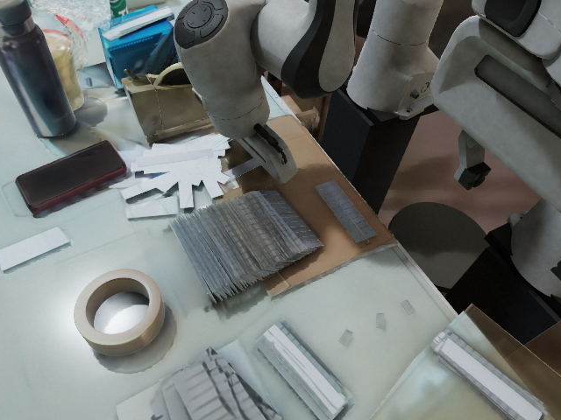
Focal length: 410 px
The Euclidean distance from the dark flask near <46, 112> to pixel <329, 199> measures 0.49 m.
Measured from the camera, the dark flask near <46, 112> is 0.68 m away.
The camera is separated from pixel <450, 411> by 0.48 m.
From the lens, the white strip near <233, 175> is about 0.70 m away.
